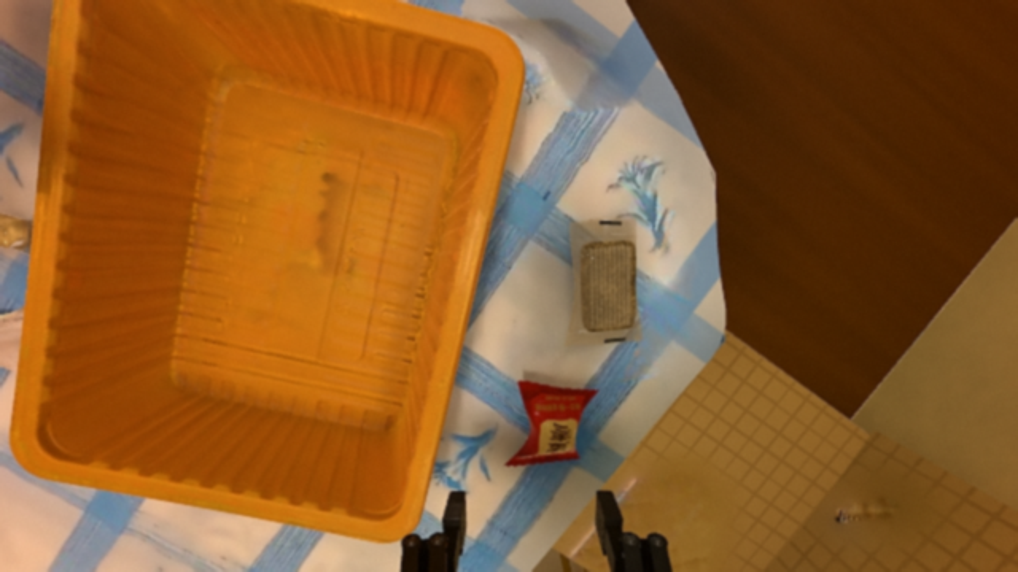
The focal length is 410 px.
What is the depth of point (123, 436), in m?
0.236
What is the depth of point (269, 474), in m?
0.236
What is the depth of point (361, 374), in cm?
27.8
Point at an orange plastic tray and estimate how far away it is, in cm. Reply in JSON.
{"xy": [263, 309], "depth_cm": 27.0}
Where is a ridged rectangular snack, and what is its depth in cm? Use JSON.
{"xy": [595, 282], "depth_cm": 26.0}
